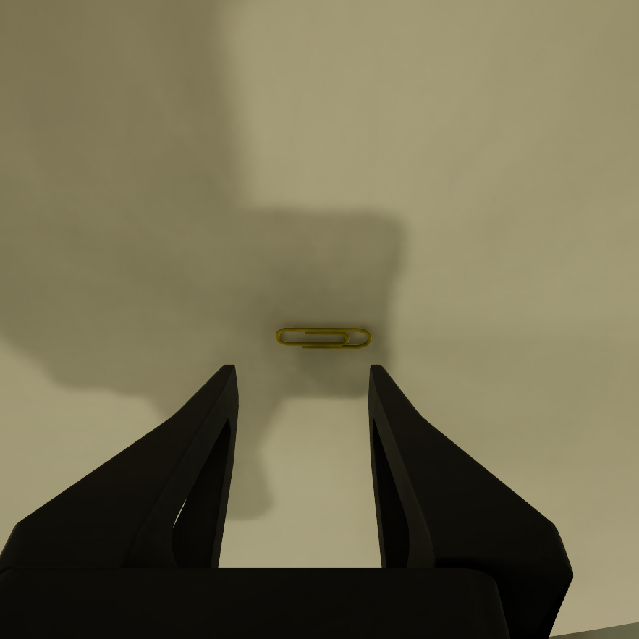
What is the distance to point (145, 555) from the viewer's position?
0.295 feet

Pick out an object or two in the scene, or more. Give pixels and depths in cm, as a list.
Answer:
- yellow clip [322, 331]: 17.5 cm

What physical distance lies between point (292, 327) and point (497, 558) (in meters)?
0.104

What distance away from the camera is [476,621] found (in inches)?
2.95

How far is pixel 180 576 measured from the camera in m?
0.080

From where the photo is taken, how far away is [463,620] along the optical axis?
0.075 meters

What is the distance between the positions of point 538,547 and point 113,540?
2.36 inches

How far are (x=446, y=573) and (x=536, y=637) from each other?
2.7 cm

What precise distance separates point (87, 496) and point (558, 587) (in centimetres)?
7.3

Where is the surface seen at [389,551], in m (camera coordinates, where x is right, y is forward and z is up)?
(0.016, 0.134, -0.053)

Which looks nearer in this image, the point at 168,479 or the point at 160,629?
the point at 160,629

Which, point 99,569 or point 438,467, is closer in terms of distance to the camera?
point 99,569

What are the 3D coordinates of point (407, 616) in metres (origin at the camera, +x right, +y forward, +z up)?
(0.011, 0.076, -0.038)

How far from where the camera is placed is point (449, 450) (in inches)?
4.30

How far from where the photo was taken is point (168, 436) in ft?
0.377

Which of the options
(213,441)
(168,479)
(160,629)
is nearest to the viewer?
(160,629)

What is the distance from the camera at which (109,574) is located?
8.1 cm

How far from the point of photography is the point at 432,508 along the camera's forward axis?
3.59 inches
